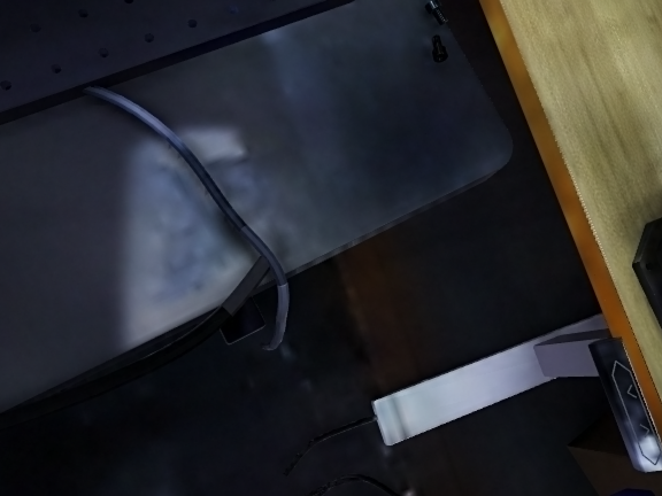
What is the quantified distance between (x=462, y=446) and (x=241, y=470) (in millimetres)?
403

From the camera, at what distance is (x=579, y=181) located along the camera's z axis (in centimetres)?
36.6

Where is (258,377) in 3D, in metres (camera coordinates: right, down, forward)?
(-0.128, 0.228, 1.077)

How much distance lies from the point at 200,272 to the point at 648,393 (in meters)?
0.270

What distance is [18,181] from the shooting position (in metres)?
0.319

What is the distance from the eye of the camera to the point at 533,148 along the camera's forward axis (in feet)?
4.200

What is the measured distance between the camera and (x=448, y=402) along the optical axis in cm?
109.7

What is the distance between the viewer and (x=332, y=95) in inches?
14.37

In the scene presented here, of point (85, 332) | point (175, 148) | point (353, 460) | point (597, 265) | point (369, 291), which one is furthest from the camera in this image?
point (369, 291)

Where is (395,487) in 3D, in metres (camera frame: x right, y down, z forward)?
(0.116, 0.428, 1.079)

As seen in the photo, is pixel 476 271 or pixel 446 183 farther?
pixel 476 271

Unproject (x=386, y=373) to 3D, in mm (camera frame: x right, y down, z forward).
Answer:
(104, 233, 1119)

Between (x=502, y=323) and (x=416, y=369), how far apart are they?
0.201 m

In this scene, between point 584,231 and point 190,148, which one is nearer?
point 190,148

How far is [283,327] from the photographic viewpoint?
365 mm

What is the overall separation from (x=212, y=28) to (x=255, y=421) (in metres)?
0.834

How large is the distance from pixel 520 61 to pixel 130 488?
3.019 feet

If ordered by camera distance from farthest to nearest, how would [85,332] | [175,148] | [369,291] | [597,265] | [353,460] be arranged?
[369,291] > [353,460] > [597,265] > [175,148] > [85,332]

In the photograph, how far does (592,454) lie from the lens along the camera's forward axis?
1.064m

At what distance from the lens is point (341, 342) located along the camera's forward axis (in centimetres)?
111.7

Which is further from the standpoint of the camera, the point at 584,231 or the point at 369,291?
the point at 369,291

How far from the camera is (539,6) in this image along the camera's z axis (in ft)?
1.276

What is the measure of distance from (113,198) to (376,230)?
145mm
